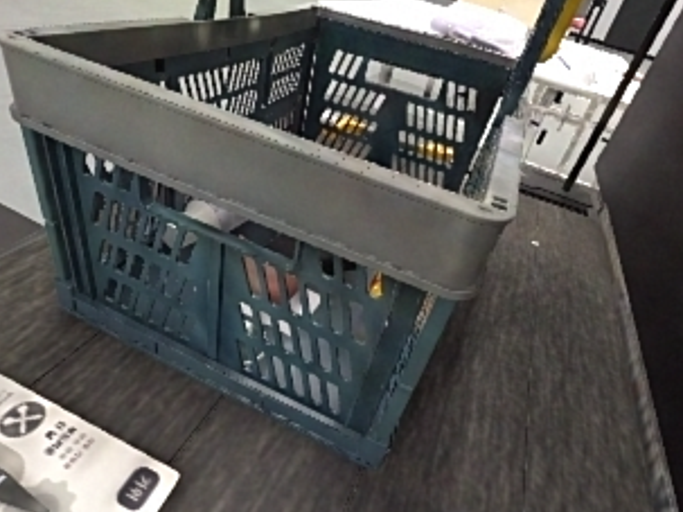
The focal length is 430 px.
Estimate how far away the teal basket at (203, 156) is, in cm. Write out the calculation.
Actual size ~ 19.2 cm
Edge pixels: (2, 57), (515, 207)
Size in the image = sqrt((515 - 2)**2 + (207 - 57)**2) = 534 px
Depth = focal length * actual size / size in the image = 430 * 19.2 / 534 = 15.5 cm
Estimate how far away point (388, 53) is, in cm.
38.4
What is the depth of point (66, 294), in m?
0.23
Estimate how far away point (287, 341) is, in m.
0.26
